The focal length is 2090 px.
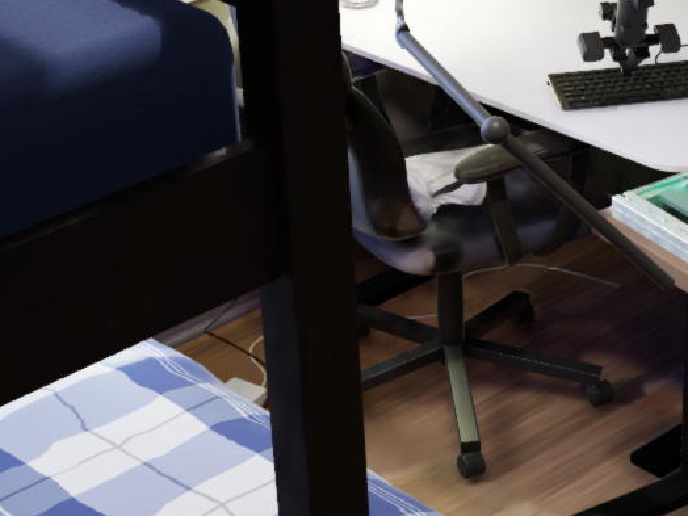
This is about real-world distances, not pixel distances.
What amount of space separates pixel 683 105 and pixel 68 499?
1.48 metres

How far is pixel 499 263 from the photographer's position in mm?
4942

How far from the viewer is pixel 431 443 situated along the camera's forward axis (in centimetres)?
428.7

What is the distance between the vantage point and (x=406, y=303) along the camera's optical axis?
15.736 ft

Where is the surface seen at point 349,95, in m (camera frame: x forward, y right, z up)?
(3.772, 0.011, 0.294)

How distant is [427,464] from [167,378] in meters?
1.00

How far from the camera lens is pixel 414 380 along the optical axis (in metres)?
4.50

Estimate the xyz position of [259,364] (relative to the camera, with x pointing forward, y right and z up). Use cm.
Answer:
(459.8, -18.6, -23.4)

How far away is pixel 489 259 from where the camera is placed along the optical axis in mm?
4026

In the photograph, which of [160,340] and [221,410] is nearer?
[221,410]

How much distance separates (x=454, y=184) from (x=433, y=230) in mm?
109

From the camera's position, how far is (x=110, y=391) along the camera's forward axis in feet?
10.89

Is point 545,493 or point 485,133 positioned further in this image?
point 545,493

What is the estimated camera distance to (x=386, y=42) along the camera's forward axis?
424.6 cm

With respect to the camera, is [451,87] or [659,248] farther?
[659,248]

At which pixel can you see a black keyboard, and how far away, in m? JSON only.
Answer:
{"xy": [577, 88], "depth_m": 3.954}

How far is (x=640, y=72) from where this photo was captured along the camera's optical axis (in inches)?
157.09

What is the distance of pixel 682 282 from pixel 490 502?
0.85 metres
